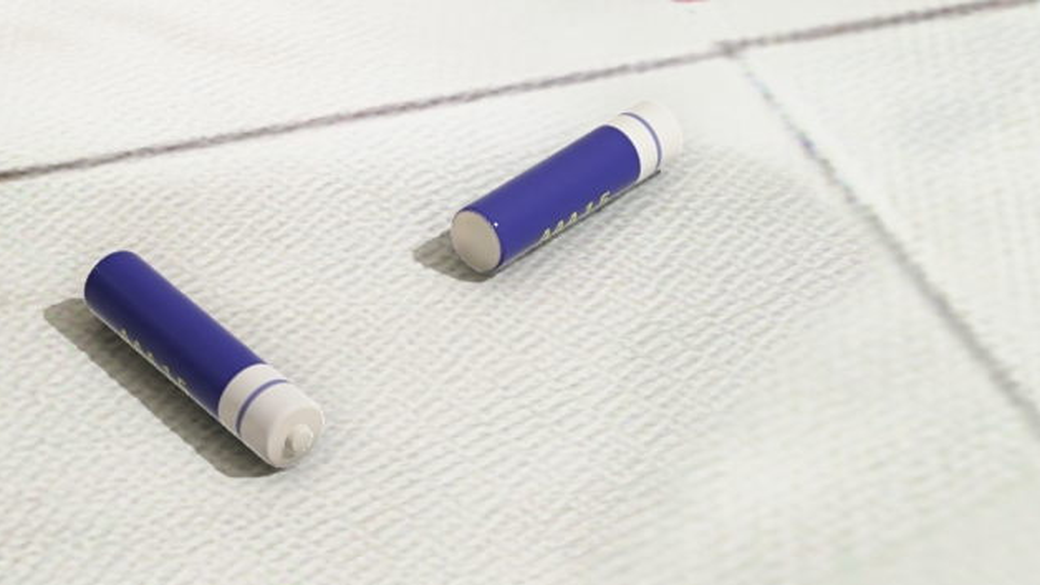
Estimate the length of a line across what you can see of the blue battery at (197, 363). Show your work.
Real span: about 1.0 cm
Opposite edges: (179, 386), (226, 329)
Span in the image = sqrt((226 - 179)^2 + (386 - 329)^2) = 74 px
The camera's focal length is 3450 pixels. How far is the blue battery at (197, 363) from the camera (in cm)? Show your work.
Depth = focal length * real span / span in the image = 3450 * 1.0 / 74 = 46.6 cm
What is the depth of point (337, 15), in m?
0.56
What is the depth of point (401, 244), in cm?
51.3
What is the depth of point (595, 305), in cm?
50.5
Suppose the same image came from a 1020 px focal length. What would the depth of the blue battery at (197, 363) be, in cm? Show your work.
Depth = focal length * real span / span in the image = 1020 * 1.0 / 74 = 13.8 cm
